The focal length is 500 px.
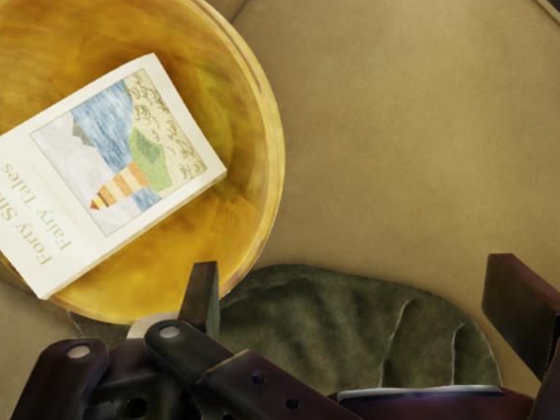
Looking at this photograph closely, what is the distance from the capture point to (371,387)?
50.5 cm

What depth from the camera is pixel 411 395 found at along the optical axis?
93 millimetres

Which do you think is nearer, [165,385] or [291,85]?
[165,385]

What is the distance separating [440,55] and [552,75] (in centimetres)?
11.6

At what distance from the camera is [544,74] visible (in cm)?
48.2

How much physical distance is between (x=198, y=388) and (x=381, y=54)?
42.6 centimetres

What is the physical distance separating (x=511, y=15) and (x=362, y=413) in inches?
18.84

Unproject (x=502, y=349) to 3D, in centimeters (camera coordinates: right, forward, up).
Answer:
(25.5, 57.7, -16.0)

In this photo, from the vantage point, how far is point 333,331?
0.520 m

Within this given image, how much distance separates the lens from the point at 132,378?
105mm

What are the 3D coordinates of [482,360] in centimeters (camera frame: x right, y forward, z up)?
(22.1, 54.9, -16.4)

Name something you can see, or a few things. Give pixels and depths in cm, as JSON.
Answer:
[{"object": "white book", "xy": [123, 142], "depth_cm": 43.0}]

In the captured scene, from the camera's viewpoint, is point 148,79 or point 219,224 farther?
point 219,224

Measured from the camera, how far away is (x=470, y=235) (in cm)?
52.9

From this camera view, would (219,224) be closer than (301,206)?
Yes

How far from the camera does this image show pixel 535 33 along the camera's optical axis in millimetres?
472

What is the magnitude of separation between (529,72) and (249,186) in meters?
0.290

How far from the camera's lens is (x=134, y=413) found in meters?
0.109
